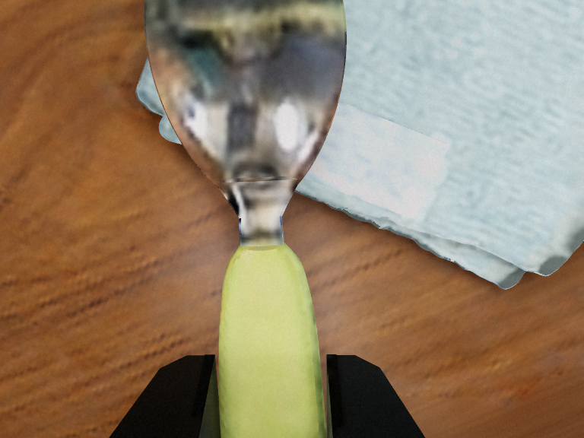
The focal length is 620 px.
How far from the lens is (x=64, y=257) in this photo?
0.557 ft

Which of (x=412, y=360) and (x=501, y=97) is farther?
(x=412, y=360)

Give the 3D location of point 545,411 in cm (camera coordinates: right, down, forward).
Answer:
(7.6, 5.8, 18.8)

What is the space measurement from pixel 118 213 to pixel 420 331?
90 mm

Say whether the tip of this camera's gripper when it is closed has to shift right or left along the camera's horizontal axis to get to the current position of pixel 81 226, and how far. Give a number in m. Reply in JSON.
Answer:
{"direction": "left", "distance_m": 0.052}

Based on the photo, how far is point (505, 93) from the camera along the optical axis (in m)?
0.139

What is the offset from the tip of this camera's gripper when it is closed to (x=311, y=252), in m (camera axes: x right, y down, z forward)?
(0.009, -0.028, 0.038)

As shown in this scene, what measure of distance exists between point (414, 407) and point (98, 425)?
96 millimetres

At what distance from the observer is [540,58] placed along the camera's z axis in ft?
0.448

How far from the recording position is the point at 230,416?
0.123 m

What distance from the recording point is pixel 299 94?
10.6 cm

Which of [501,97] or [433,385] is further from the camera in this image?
[433,385]

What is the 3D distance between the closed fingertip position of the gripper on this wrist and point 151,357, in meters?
0.062

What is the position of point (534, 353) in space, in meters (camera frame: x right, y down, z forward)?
(0.070, 0.039, 0.181)

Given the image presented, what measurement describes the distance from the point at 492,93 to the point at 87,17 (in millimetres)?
96

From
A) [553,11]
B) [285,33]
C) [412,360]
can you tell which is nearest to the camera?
[285,33]

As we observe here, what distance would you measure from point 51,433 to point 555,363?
5.99 inches

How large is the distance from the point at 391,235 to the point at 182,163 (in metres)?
0.058

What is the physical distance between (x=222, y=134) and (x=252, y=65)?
0.043ft

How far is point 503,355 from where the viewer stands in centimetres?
18.1

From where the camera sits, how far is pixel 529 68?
0.137 m

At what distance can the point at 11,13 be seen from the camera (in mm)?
147

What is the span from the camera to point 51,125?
6.17 inches

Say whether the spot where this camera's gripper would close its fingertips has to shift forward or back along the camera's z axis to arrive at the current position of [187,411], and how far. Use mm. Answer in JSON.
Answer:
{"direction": "back", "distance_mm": 26}

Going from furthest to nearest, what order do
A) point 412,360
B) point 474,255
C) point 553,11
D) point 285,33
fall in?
1. point 412,360
2. point 474,255
3. point 553,11
4. point 285,33

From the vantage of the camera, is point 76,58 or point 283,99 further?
point 76,58

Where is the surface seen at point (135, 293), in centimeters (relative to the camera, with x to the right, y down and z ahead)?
(-4.3, 2.1, 17.4)
